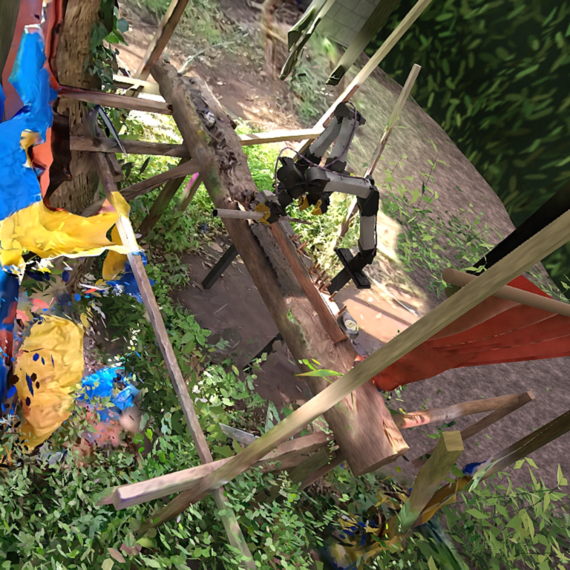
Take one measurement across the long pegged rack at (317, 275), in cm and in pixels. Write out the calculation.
Real size ~ 10.7 cm
Endpoints: (302, 284), (326, 271)
Size in the image = sqrt((326 - 302)**2 + (284 - 271)**2) = 27 px
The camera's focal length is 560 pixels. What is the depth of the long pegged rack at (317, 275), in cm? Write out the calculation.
Distance from the camera = focal length * real size / size in the image = 560 * 10.7 / 27 = 221.9 cm
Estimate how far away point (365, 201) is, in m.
2.055
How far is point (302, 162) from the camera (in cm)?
251.1
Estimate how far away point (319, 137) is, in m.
2.463
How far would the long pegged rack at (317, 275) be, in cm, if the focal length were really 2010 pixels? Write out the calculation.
Distance from the camera = focal length * real size / size in the image = 2010 * 10.7 / 27 = 796.6 cm
